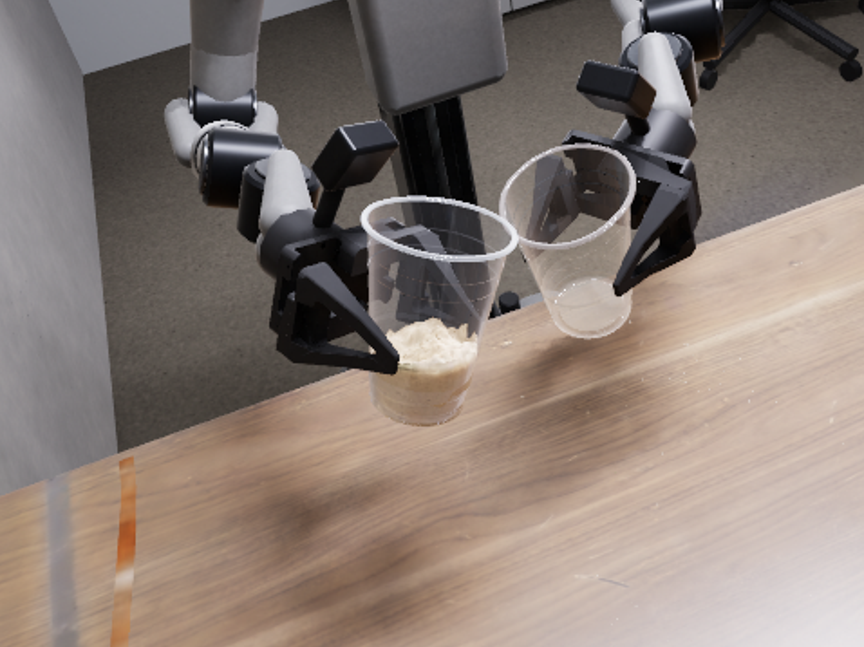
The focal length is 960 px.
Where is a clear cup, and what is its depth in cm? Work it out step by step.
Position in the image: (423, 248)
Edges: (440, 198), (440, 422)
Apparent size = 422 − 198 = 224 px
Actual size ≈ 14.1 cm
Depth = focal length × actual size ÷ apparent size = 960 × 14.1 ÷ 224 = 60.4 cm
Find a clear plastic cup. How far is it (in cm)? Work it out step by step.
Position in the image: (546, 239)
Edges: (546, 152), (628, 314)
Apparent size = √((628 − 546)² + (314 − 152)²) = 182 px
Actual size ≈ 13.6 cm
Depth = focal length × actual size ÷ apparent size = 960 × 13.6 ÷ 182 = 71.7 cm
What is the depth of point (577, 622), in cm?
65.7
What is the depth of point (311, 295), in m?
0.585
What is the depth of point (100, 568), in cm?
75.0
